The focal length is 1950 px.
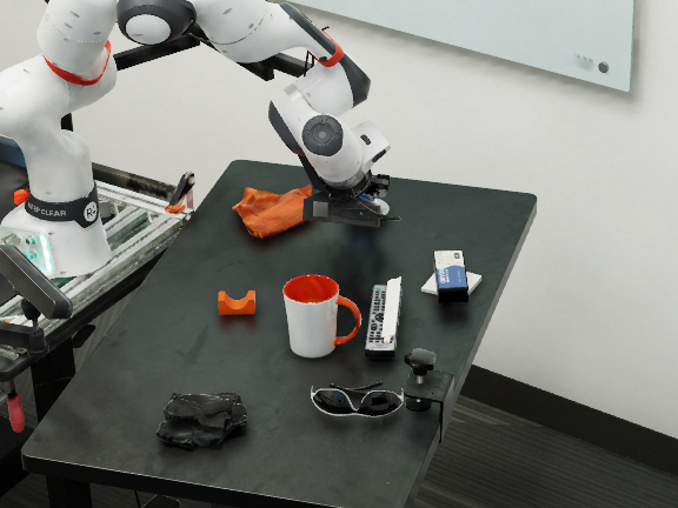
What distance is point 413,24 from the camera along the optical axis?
4075 mm

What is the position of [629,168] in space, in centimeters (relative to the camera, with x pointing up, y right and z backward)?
(17.2, 58.4, -394.2)

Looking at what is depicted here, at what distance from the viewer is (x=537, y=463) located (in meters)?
4.29

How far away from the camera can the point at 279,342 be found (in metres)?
3.21

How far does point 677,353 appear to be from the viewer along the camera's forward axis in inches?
160.46

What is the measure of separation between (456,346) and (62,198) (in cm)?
72.3

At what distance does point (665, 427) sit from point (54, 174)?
1555 millimetres

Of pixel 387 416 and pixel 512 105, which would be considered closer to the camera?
pixel 387 416

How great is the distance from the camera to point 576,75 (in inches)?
152.67

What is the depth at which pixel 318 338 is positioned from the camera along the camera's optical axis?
10.314 ft

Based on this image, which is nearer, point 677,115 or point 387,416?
point 387,416

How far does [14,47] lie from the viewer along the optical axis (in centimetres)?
496.4

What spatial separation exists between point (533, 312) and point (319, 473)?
1459 mm

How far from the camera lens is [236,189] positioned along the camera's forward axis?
3.67 m

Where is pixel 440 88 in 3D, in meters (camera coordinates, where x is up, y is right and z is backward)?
(0.351, 0.216, -4.153)

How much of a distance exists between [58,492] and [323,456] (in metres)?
0.96

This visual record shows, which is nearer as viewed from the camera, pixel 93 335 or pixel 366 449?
pixel 366 449
